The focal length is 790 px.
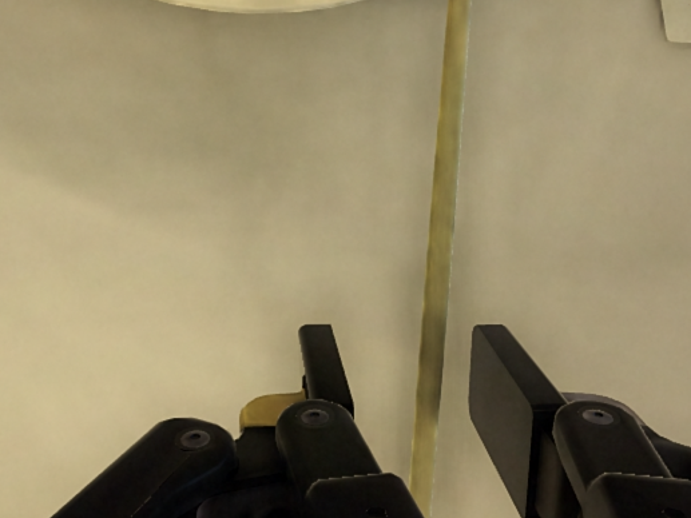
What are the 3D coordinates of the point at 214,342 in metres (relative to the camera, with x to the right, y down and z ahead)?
(-0.035, 0.022, 0.205)

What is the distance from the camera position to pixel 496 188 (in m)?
0.21

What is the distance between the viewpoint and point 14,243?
199mm

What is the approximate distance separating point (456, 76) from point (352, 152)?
60 millimetres

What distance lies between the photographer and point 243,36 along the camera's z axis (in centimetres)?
20.0

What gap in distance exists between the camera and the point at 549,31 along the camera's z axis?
0.678ft

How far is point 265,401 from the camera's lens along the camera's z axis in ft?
0.45

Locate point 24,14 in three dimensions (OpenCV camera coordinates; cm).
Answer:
(-8.4, -6.5, 19.5)

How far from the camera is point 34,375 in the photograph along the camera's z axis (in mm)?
202

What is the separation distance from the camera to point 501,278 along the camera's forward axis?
210mm

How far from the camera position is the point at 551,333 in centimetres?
21.2

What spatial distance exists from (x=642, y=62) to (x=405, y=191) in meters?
0.07

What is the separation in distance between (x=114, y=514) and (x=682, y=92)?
17.7 centimetres

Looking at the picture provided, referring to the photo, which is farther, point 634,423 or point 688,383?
point 688,383

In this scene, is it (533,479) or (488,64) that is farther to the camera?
(488,64)

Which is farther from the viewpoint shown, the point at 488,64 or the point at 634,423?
the point at 488,64
